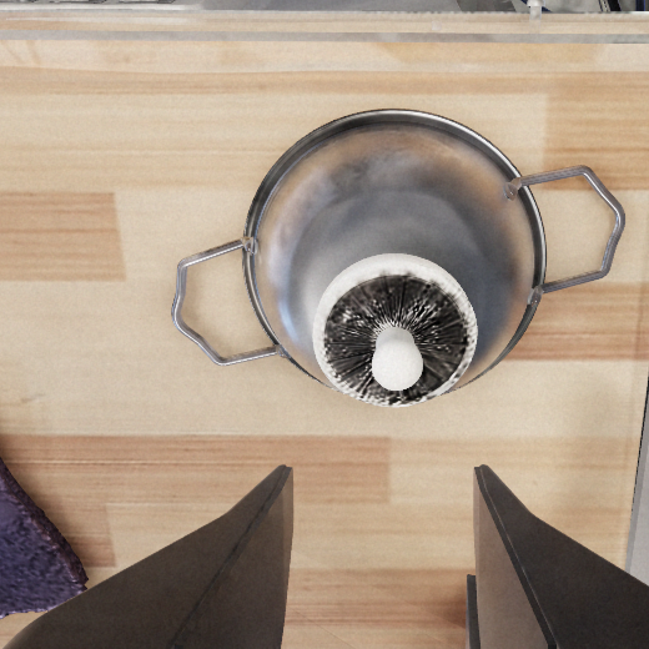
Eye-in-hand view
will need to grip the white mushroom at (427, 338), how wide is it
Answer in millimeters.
About 45 millimeters
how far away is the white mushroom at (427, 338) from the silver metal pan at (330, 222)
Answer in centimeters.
About 4.4 centimeters
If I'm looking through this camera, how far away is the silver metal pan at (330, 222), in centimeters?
About 26.0 centimeters
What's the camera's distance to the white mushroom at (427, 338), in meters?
About 0.247 meters
